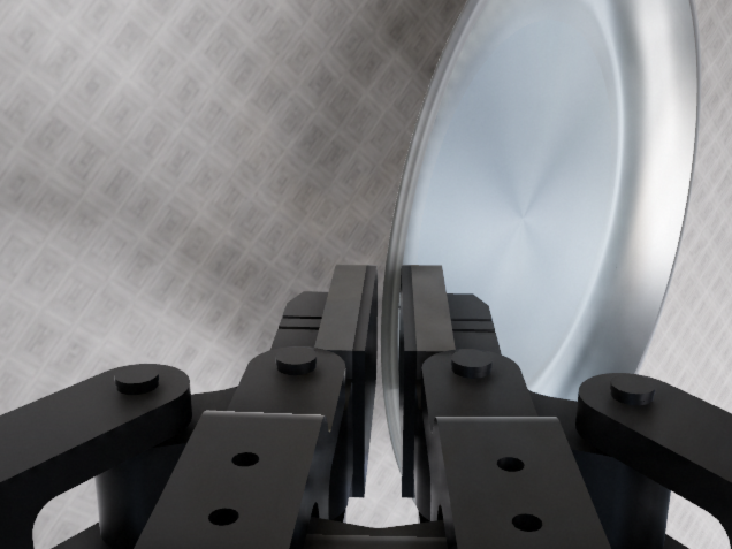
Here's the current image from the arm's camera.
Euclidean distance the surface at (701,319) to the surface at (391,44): 7.3 inches
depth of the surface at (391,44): 8.9 inches
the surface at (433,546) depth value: 3.4 inches
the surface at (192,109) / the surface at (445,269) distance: 2.4 inches
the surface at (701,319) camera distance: 13.8 inches
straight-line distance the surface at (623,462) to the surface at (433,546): 1.2 inches
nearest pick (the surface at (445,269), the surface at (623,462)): the surface at (623,462)
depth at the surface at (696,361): 14.1 inches
